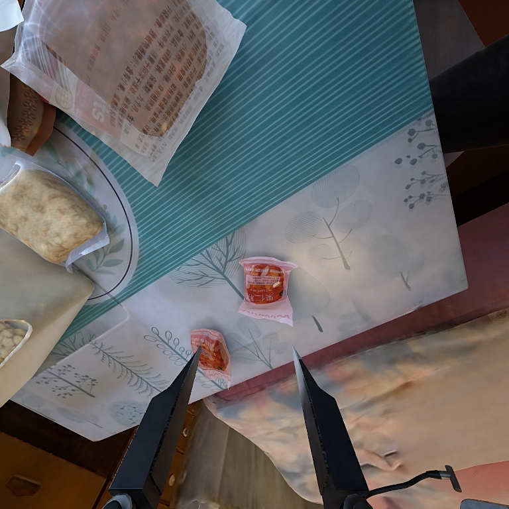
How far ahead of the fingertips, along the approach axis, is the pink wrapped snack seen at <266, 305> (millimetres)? 71
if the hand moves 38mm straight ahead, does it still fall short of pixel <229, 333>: yes
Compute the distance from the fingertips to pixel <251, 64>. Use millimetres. 202
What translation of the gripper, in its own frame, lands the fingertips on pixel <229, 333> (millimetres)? 28 to the left, 85 down, 92 forward
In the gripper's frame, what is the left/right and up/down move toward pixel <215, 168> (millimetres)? 30 to the left, 112 up
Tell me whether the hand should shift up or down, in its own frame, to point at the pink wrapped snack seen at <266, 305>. down
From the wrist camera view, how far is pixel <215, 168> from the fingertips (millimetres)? 147
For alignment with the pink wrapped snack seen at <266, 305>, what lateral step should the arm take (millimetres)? 18 to the right
